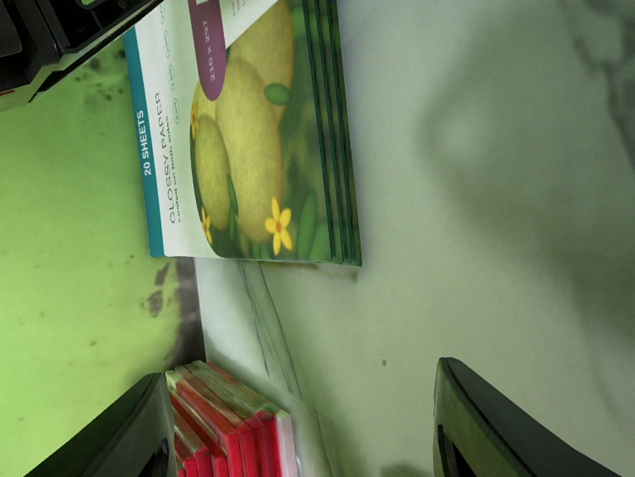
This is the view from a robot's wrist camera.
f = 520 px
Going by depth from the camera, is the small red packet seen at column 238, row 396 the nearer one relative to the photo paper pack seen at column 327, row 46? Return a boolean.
false

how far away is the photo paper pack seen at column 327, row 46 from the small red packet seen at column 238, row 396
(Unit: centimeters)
about 27.0 centimeters

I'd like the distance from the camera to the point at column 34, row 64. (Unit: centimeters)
about 16.0 centimeters

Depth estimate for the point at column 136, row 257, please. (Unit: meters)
about 0.501 meters

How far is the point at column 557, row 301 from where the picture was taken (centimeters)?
about 15.6 centimeters

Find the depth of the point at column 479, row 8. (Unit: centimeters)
about 16.8 centimeters

